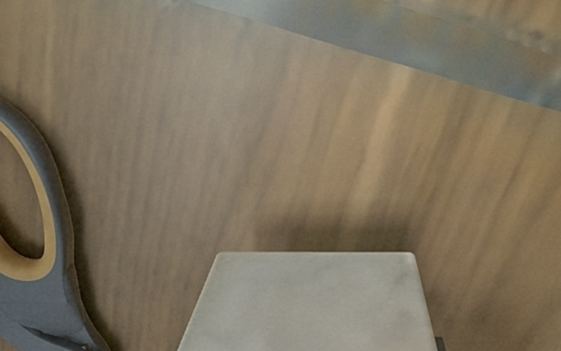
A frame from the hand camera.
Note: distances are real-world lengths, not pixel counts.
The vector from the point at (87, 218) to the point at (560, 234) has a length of 170 mm.
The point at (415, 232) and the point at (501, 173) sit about 36 mm from each other.
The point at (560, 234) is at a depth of 202 mm.
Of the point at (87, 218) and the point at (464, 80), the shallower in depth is the point at (464, 80).
